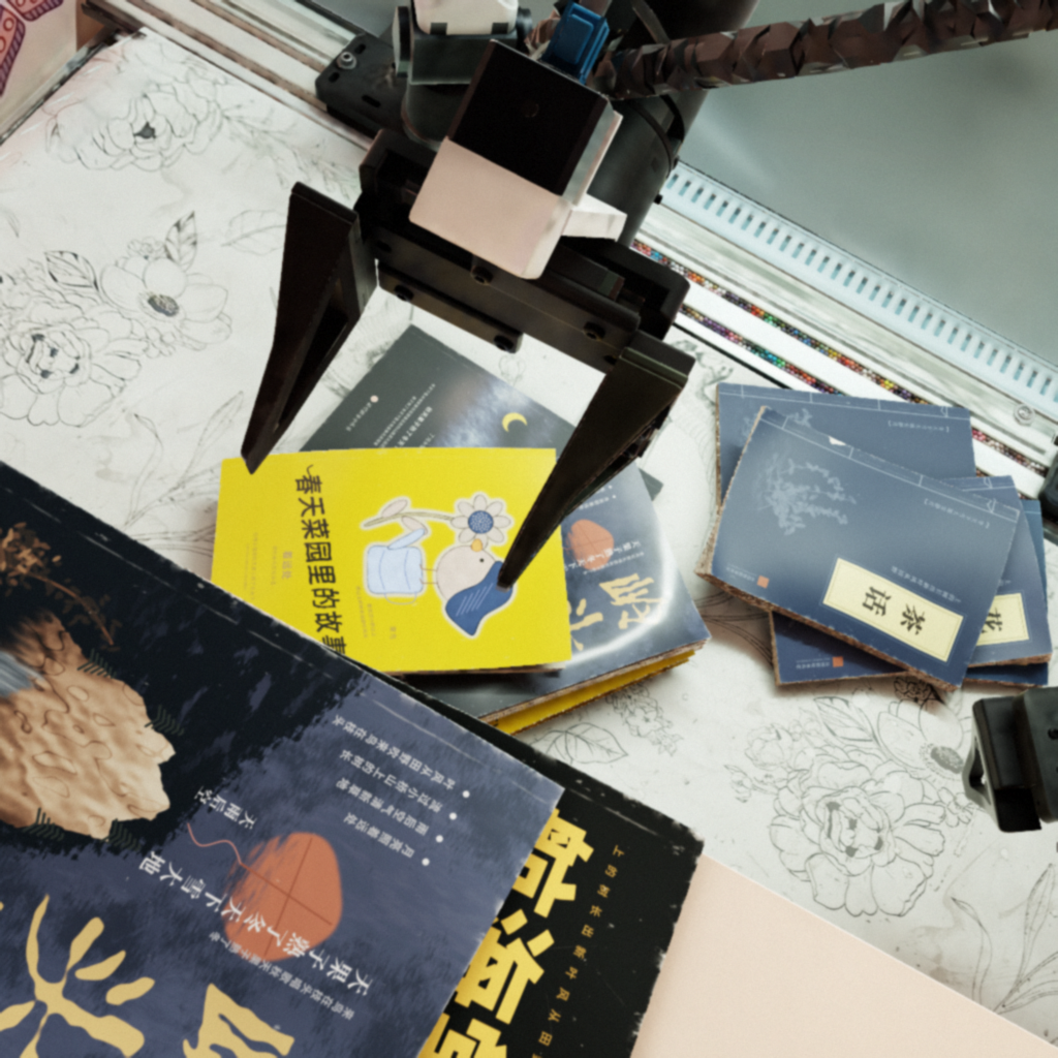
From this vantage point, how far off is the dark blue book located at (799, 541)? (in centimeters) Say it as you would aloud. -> Eighty-one centimetres
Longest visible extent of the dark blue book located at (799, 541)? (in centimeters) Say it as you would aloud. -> Eighteen centimetres
